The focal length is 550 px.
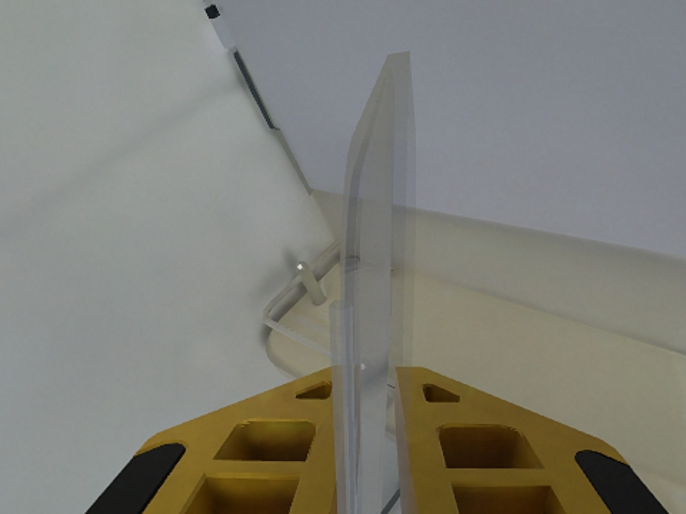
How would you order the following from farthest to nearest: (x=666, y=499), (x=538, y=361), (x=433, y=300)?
(x=433, y=300), (x=538, y=361), (x=666, y=499)

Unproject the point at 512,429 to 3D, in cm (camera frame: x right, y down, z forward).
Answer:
(2.2, 2.3, 7.1)

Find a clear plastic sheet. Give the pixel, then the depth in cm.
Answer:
[380,427], 6.1 cm

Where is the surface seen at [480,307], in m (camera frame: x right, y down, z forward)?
(0.080, 0.030, 0.315)

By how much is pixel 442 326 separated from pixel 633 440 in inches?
4.59

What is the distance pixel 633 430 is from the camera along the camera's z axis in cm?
22.8

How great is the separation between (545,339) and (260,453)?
234mm

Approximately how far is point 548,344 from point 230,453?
0.240m

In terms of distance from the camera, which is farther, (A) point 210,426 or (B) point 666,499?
(B) point 666,499

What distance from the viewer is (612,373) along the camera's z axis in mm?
252

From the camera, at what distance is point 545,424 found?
0.234ft

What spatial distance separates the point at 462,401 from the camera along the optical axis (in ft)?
0.258

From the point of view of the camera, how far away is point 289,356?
34.4 centimetres

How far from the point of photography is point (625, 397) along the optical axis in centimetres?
24.1

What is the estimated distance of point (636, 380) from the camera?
9.64 inches

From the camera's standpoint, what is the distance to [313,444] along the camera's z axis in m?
0.068

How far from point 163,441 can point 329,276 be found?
32.4 cm

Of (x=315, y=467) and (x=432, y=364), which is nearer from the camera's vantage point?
(x=315, y=467)
